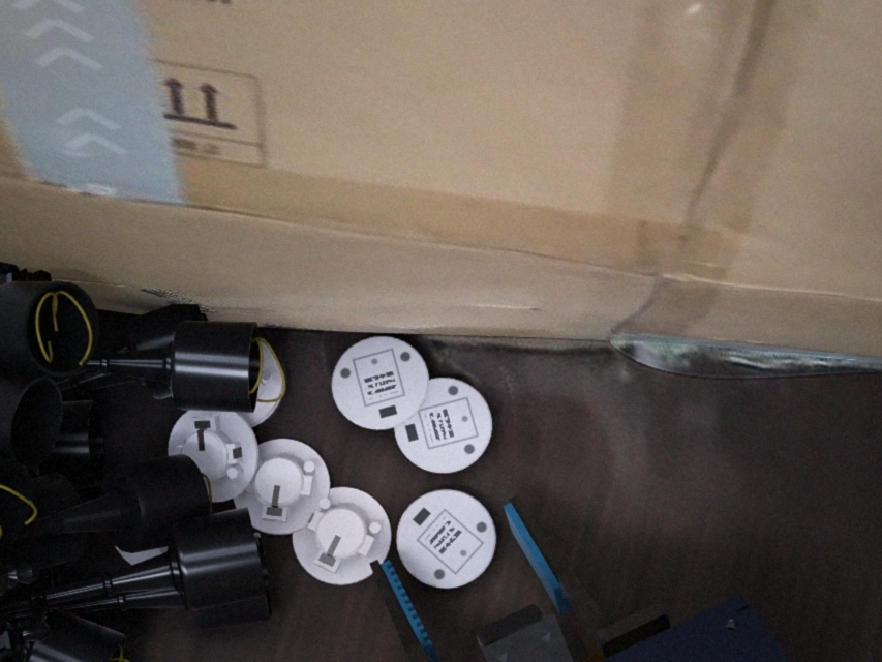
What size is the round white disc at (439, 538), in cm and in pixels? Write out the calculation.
Physical size ≈ 3.9 cm
Edges: (397, 538), (496, 538)
Size in pixels = 496 - 397 = 99 px
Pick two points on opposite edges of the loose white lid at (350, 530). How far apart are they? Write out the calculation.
Physical size ≈ 3.9 cm
Edges: (313, 576), (376, 501)
Size in pixels = √((376 - 313)² + (576 - 501)²) = 98 px
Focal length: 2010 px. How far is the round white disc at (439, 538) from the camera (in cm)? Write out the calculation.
Depth = focal length × physical size / size in pixels = 2010 × 3.9 / 99 = 79.2 cm
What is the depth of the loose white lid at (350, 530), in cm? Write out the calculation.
Depth = focal length × physical size / size in pixels = 2010 × 3.9 / 98 = 80.0 cm
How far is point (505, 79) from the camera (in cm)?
55.4
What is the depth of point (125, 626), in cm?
78.2
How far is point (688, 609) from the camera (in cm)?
79.4
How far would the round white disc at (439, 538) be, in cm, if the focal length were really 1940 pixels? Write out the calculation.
Depth = focal length × physical size / size in pixels = 1940 × 3.9 / 99 = 76.4 cm
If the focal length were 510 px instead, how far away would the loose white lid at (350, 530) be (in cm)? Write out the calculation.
Depth = focal length × physical size / size in pixels = 510 × 3.9 / 98 = 20.3 cm
